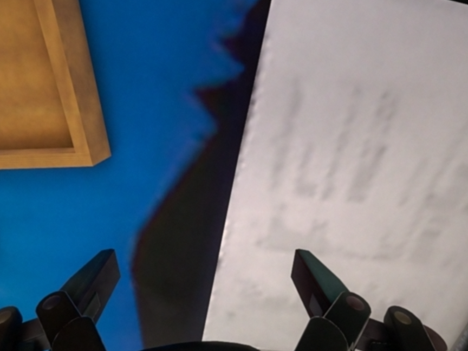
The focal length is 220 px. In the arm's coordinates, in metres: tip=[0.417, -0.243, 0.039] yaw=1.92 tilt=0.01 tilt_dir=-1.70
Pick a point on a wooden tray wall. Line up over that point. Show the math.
Wooden tray wall: at (65, 58)
Where the gripper would land: (207, 215)
Error right in the image ≈ -0.068 m
Error up in the image ≈ 0.102 m
Image right, in the arm's axes = (cos(yaw), sin(yaw)) = (cos(1.92), sin(1.92)) = (-0.342, 0.940)
Image up, in the arm's axes = (-sin(yaw), cos(yaw)) = (-0.940, -0.342)
Move = error right × image right + error up × image up = -0.068 × (-0.342, 0.940) + 0.102 × (-0.940, -0.342) = (-0.073, -0.099) m
Goal = tip + move = (0.417, -0.243) + (-0.073, -0.099) = (0.344, -0.342) m
Distance to move = √((-0.073)² + (-0.099)²) = 0.123 m
Lined up to begin with (within 0.02 m)? 0.123 ≥ 0.02, so no
